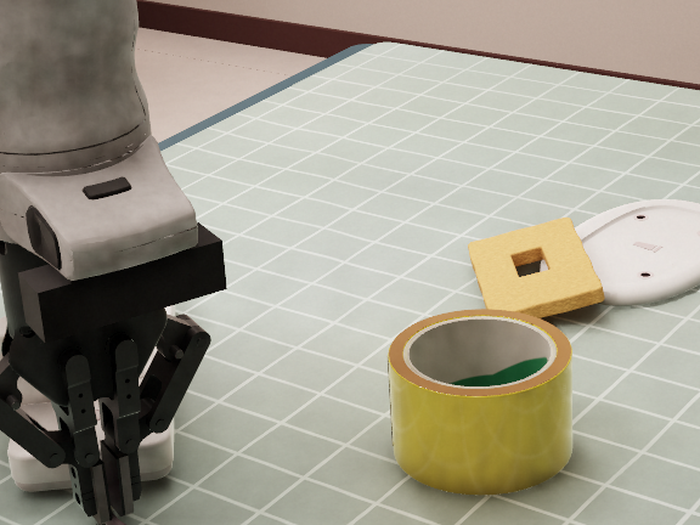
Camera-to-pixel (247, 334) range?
about 1.069 m
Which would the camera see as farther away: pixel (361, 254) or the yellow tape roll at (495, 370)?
pixel (361, 254)
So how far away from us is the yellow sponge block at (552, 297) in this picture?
about 1.051 m
